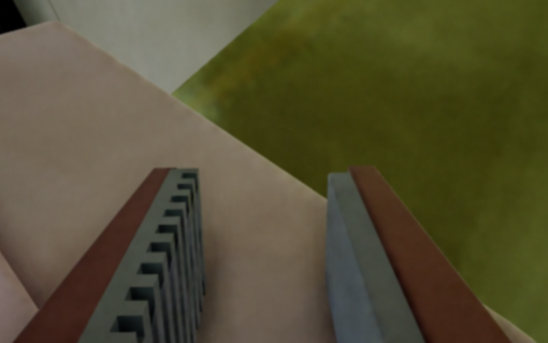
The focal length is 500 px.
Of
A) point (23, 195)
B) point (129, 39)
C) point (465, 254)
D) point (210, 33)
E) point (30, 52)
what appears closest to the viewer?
point (23, 195)

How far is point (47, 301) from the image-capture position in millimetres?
41

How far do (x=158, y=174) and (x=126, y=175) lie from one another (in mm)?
31

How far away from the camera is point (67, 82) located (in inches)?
4.94

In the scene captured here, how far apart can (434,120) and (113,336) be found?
0.414 ft

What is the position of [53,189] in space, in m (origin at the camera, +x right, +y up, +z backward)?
(-0.042, -0.003, -0.094)

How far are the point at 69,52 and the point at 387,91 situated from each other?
0.09m

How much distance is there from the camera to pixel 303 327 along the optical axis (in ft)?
0.23

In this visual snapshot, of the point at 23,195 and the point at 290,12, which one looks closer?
the point at 23,195

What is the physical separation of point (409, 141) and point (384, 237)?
11.0 centimetres

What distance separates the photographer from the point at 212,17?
348 mm

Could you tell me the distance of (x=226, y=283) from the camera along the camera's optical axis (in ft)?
0.25

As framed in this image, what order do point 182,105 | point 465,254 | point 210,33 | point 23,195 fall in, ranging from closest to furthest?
1. point 23,195
2. point 182,105
3. point 465,254
4. point 210,33

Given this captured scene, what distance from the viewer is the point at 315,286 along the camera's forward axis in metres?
0.08

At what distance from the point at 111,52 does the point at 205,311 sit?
0.49m

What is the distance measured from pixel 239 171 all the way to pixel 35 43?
0.09 metres

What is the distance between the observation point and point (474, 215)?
15.2 cm

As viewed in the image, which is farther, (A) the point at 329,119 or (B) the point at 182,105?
(A) the point at 329,119

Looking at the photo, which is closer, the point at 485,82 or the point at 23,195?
the point at 23,195

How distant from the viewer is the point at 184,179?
0.218 feet

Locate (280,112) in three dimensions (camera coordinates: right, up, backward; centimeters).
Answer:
(0.3, 2.4, -19.9)

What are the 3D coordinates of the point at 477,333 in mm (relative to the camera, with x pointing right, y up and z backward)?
(15, -12, -37)

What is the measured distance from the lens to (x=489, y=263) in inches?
6.17
